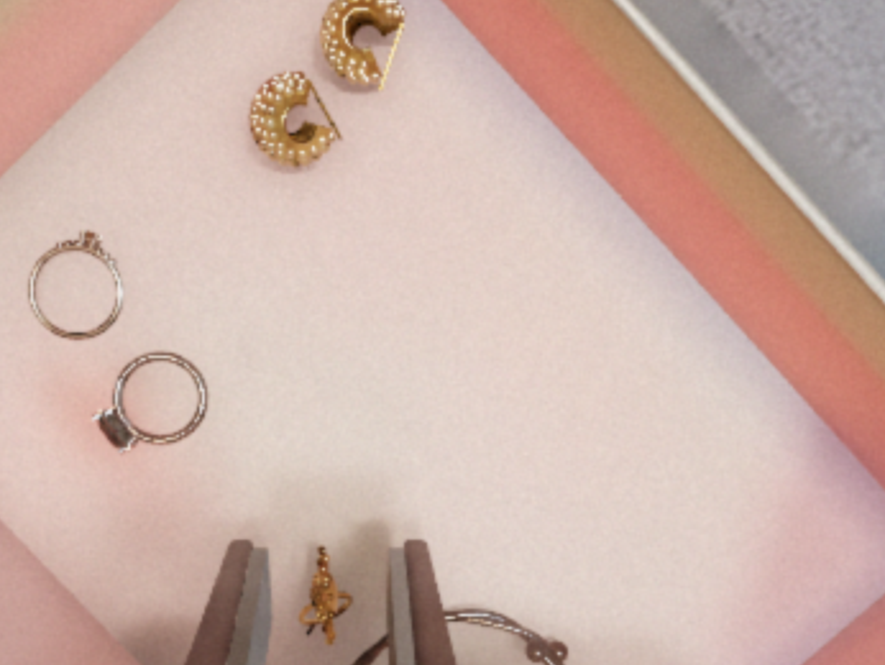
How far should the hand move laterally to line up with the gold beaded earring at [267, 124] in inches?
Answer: 0.5 inches left.
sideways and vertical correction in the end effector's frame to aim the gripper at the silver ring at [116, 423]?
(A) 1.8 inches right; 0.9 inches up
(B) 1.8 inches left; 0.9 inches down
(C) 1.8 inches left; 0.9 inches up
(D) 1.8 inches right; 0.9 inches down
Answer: (C)
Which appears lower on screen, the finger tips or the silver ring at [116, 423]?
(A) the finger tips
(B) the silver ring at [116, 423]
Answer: (A)
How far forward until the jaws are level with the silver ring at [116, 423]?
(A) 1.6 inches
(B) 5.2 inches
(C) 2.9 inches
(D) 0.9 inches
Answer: (D)
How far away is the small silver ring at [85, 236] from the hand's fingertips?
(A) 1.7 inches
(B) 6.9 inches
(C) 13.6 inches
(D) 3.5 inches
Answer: (D)
